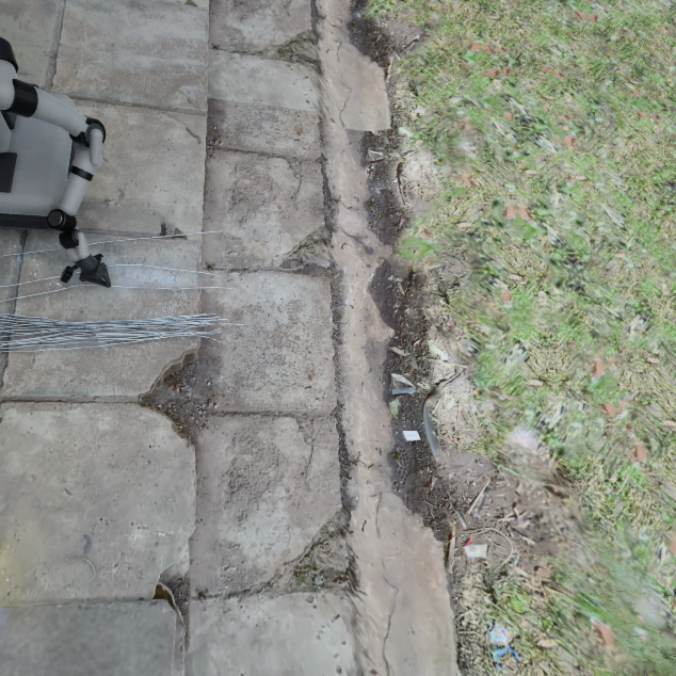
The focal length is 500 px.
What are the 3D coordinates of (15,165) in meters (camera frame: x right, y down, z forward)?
(-1.033, -0.552, 1.599)

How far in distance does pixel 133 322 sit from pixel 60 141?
64.9 cm

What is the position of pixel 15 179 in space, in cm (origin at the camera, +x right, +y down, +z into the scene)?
(-102.2, -50.2, 158.3)

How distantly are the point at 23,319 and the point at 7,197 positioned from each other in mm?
384

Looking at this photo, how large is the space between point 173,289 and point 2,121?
0.710 metres

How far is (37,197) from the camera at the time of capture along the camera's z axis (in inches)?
62.32

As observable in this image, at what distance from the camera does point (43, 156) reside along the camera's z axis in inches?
64.28

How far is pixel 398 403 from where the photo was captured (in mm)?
2137

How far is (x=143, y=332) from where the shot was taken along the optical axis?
5.634ft

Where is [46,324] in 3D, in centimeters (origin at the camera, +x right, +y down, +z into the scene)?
(-96.0, -4.4, 165.0)

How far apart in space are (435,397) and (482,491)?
411 millimetres

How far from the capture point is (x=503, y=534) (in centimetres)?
195.9

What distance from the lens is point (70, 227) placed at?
1572 mm

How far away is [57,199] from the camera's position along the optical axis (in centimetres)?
161.0

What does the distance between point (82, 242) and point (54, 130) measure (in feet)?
1.409

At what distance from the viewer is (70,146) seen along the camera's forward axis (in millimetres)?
1722

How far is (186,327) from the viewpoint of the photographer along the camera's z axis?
1.750 metres

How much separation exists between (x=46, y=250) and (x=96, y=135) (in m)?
0.478
